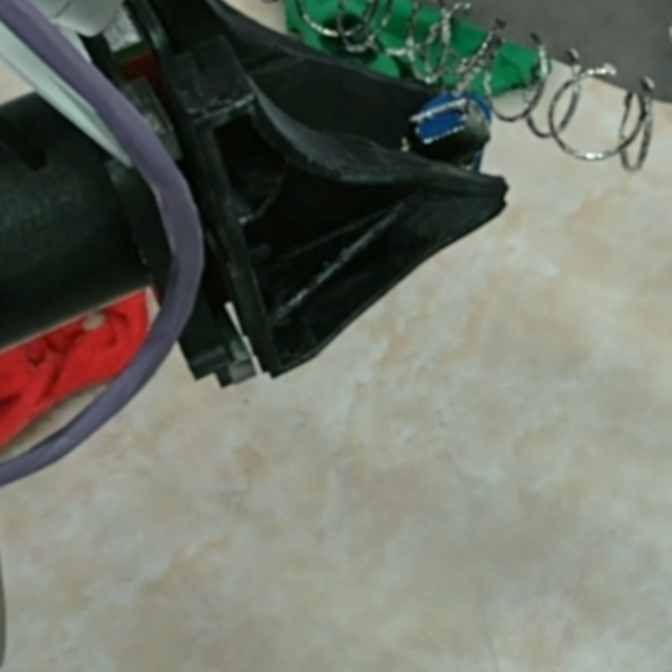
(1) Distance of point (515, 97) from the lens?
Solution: 868 mm
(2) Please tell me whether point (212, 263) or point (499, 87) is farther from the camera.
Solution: point (499, 87)
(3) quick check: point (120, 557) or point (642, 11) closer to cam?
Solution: point (642, 11)
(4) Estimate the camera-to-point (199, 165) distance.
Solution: 281 mm
